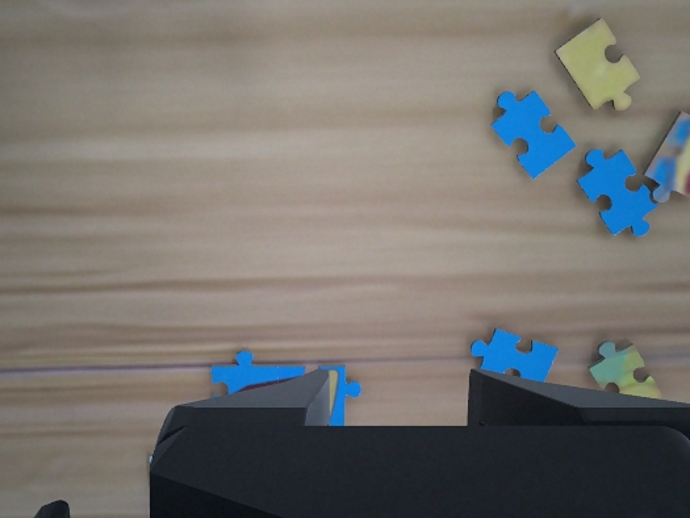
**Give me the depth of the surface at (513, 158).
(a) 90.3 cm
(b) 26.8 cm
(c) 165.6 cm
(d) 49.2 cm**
b

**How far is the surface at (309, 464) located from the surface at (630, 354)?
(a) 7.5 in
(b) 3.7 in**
a

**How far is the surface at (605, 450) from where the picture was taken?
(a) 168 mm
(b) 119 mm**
b

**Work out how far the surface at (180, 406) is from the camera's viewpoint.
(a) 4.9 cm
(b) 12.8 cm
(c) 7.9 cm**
b

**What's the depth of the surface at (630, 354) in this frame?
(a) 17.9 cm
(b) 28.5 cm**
b

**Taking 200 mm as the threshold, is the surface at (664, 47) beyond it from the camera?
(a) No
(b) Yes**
b

